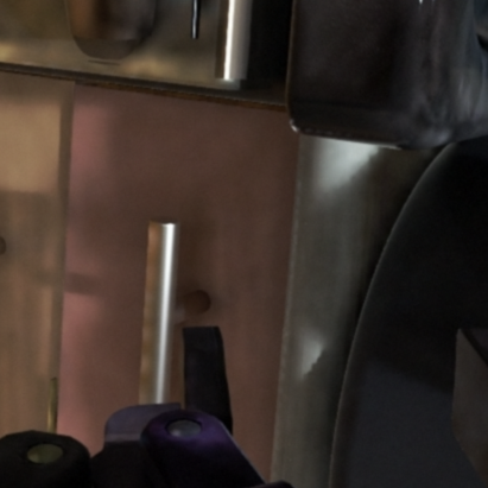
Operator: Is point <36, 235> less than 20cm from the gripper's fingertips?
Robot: no
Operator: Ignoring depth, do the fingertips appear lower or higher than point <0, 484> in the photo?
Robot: higher
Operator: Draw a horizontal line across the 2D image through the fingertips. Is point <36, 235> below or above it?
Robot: above
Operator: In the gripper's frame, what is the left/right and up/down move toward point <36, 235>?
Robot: 9.5cm left; 4.8cm down
